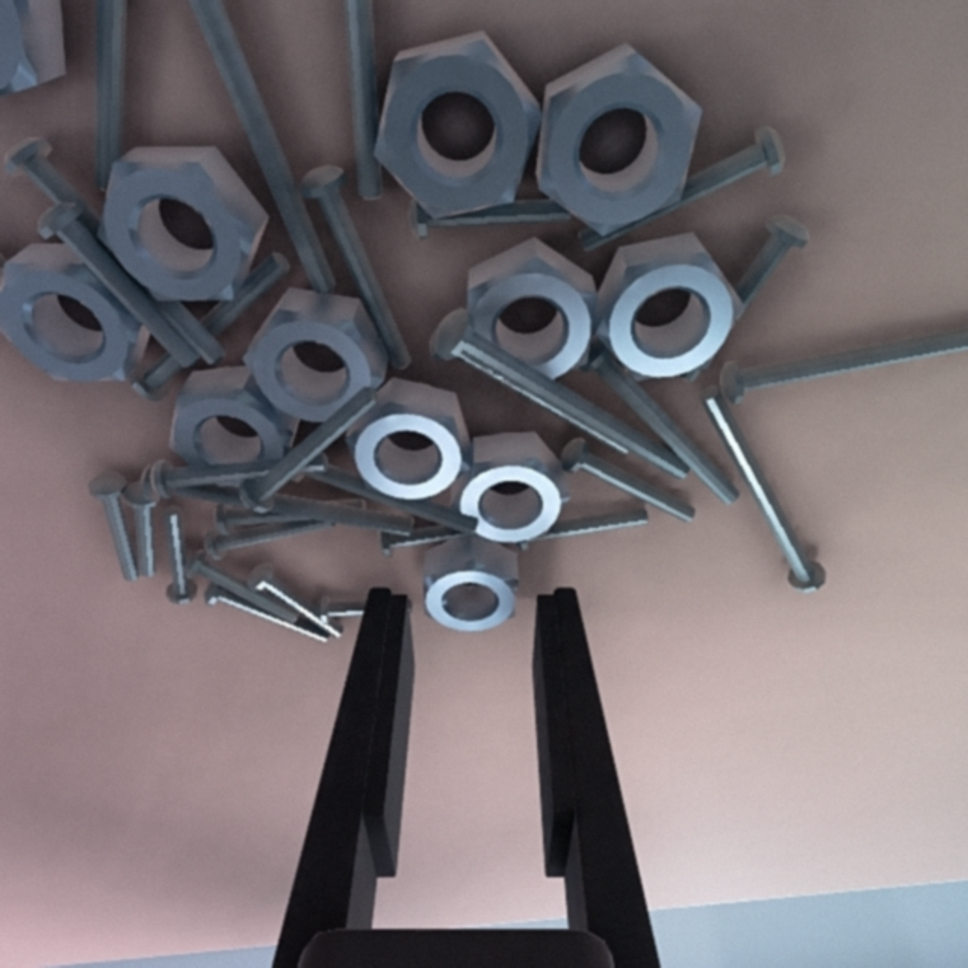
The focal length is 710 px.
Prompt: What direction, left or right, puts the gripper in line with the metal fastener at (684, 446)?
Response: right

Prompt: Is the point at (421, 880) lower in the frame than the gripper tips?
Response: yes

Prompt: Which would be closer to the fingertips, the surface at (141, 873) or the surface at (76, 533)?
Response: surface at (76, 533)

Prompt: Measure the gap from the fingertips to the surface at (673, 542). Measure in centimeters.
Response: 4.3

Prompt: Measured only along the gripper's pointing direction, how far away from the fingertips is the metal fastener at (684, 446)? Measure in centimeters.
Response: 0.7

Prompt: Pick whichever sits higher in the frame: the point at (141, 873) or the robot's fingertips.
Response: the robot's fingertips

